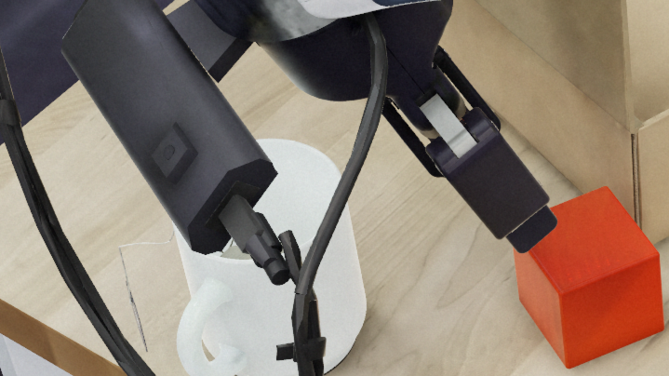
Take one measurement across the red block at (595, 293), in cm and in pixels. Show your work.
Physical size ≈ 7.2 cm
Edges: (559, 203), (618, 349)
Size in pixels = √((618 - 559)² + (349 - 203)²) = 157 px
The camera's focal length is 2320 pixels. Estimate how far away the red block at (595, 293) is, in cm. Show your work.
Depth = focal length · physical size / size in pixels = 2320 · 7.2 / 157 = 106.4 cm
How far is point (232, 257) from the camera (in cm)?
104.6
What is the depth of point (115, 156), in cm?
119.6
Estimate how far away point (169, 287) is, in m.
1.126
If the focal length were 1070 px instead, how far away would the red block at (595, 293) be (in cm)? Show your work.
Depth = focal length · physical size / size in pixels = 1070 · 7.2 / 157 = 49.1 cm
